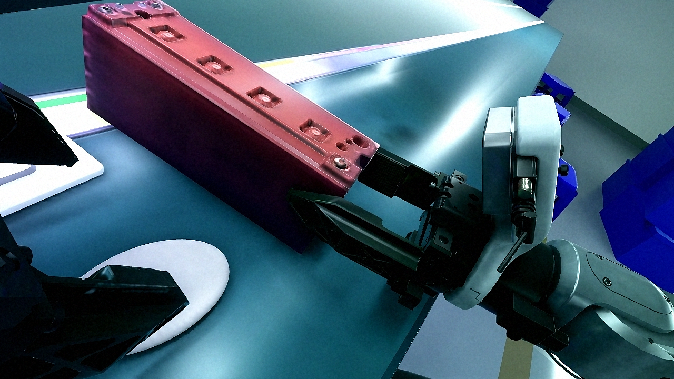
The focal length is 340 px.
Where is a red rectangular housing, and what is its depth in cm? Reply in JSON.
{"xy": [187, 109], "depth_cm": 19.4}
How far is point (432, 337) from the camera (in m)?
1.142
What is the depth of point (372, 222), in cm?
17.1
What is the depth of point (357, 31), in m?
0.612
